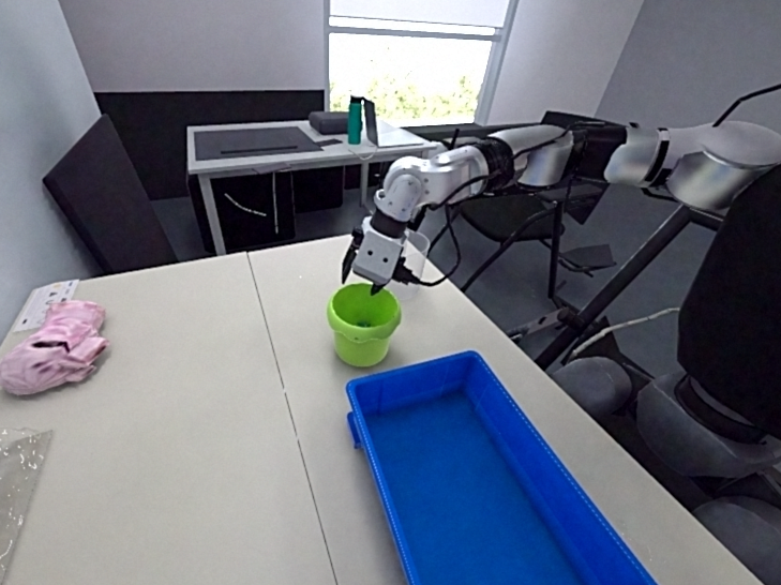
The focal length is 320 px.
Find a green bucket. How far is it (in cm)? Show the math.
Position in the image: (351, 345)
Edge pixels: (364, 282), (364, 366)
Size in pixels = 366 - 282 = 84 px
True size: about 13.5 cm
Depth = focal length * true size / size in pixels = 320 * 13.5 / 84 = 51.4 cm
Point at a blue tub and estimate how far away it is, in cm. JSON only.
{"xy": [534, 573], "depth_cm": 32.6}
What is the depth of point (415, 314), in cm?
63.1
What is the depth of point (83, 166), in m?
0.95
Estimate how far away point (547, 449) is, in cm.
34.7
